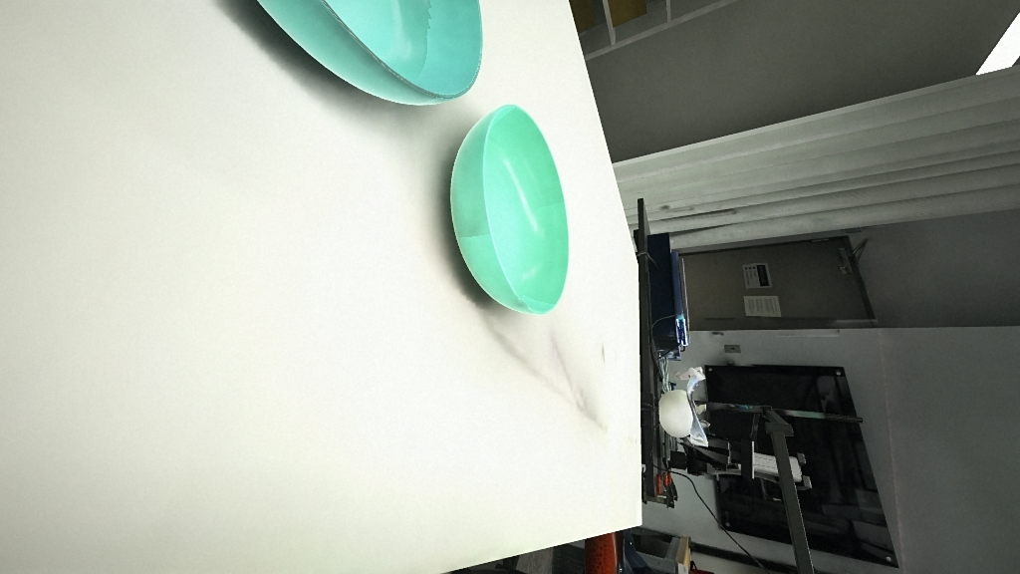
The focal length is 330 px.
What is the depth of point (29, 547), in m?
0.074
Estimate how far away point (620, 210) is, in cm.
88.7
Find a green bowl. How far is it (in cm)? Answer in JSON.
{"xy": [517, 214], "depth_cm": 30.3}
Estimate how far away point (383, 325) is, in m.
0.165
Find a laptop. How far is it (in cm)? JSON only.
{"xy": [678, 310], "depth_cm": 131.6}
